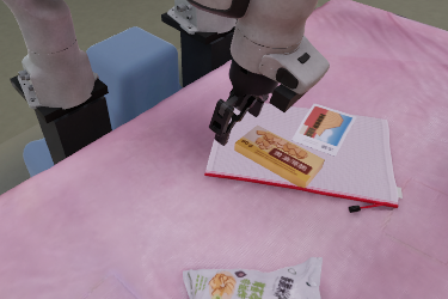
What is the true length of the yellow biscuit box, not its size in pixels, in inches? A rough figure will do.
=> 6
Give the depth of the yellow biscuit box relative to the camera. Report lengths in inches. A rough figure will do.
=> 30
